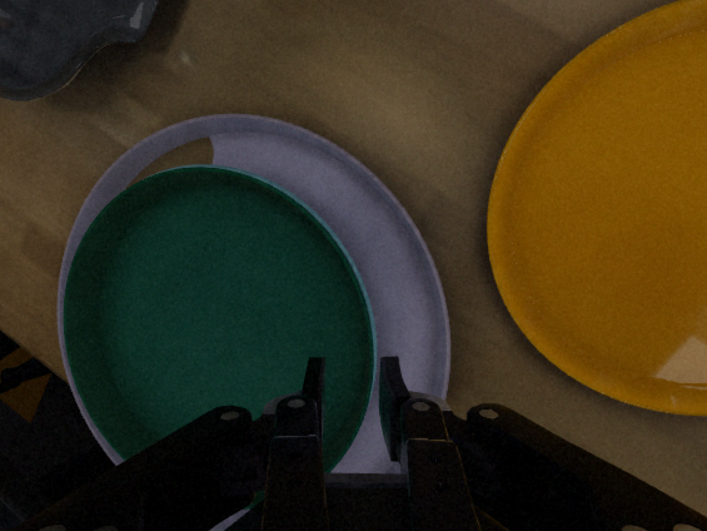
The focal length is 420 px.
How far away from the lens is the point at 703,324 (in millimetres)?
195

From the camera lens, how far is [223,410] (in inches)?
4.65

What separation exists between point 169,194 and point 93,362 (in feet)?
0.378

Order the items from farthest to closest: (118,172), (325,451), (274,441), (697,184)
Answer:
1. (118,172)
2. (325,451)
3. (697,184)
4. (274,441)

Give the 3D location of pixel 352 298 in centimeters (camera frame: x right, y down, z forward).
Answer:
(-0.1, 1.7, 21.5)

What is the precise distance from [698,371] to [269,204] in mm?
221

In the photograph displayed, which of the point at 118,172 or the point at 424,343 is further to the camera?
the point at 118,172

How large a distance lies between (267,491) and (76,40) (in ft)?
0.843

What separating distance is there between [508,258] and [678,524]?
13.9 cm

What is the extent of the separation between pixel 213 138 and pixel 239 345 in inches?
4.70

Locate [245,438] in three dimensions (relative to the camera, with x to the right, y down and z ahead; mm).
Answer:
(-30, 48, 114)

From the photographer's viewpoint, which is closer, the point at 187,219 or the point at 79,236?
the point at 187,219

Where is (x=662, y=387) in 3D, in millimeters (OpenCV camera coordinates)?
(146, 58, 201)

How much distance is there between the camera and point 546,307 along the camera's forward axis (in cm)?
20.9

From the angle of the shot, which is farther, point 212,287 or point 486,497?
point 212,287

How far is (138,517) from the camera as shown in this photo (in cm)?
7.8

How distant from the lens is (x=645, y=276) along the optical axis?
0.646 ft

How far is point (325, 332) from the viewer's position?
0.726ft

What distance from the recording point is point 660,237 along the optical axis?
0.633 feet

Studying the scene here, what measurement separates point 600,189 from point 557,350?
7.8 centimetres

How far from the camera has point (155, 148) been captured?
9.48 inches

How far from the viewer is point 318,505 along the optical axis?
0.254ft

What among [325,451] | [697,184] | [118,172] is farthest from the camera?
[118,172]
